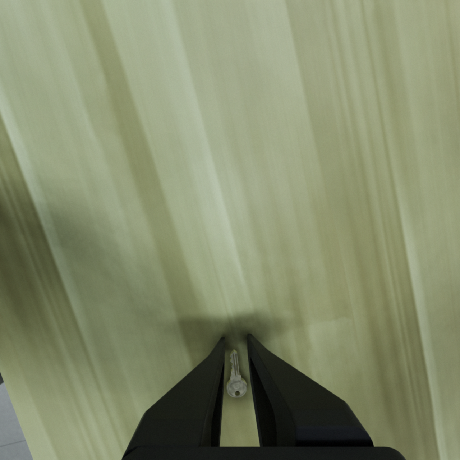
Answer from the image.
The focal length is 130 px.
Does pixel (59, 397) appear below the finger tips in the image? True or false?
true

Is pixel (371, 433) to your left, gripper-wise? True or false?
false

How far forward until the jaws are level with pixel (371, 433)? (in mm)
13

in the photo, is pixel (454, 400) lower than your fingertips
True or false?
true

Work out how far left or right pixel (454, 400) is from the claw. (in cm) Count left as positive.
-18.6

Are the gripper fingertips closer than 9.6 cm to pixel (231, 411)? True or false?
true

